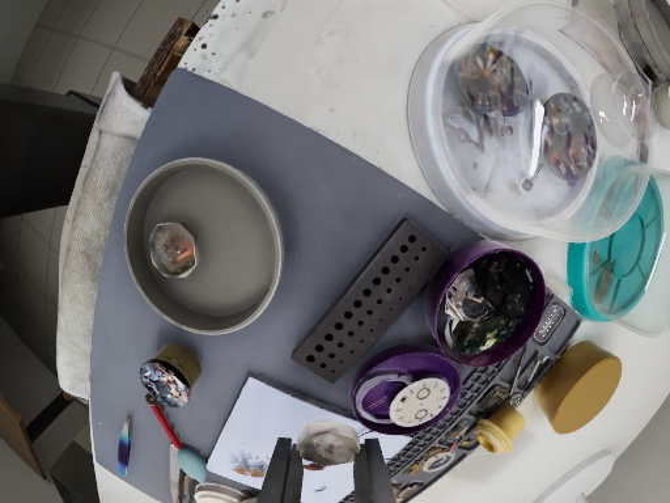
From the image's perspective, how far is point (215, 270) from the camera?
11.4cm

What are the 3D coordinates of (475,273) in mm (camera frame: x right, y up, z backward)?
(53, -8, -102)

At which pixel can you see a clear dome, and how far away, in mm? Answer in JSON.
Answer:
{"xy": [526, 98], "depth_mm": 55}

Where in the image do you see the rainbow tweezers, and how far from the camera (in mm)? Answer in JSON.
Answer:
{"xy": [123, 452], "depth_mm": 148}

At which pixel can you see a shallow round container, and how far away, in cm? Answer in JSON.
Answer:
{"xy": [232, 204], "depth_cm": 10.7}

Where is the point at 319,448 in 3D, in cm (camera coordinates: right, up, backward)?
(-0.4, -5.4, -6.8)

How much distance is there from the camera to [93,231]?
16.0cm

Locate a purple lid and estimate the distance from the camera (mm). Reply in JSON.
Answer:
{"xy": [412, 356], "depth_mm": 123}

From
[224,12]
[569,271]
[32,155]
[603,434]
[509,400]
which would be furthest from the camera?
[32,155]

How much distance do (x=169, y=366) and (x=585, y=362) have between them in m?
0.207

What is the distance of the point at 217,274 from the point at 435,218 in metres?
0.090

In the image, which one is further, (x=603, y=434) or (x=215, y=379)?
(x=603, y=434)

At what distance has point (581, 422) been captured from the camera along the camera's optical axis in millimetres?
114

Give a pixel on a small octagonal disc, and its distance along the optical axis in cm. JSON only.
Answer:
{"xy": [338, 446], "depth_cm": 6.8}

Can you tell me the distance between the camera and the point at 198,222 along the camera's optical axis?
109mm

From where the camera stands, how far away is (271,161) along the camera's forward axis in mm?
106

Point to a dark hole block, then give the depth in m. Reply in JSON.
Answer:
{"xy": [385, 286], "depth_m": 0.110}

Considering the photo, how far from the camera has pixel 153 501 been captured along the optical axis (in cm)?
17.8

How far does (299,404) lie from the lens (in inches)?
5.03

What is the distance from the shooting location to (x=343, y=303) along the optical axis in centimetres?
11.2

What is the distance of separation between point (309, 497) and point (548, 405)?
163mm
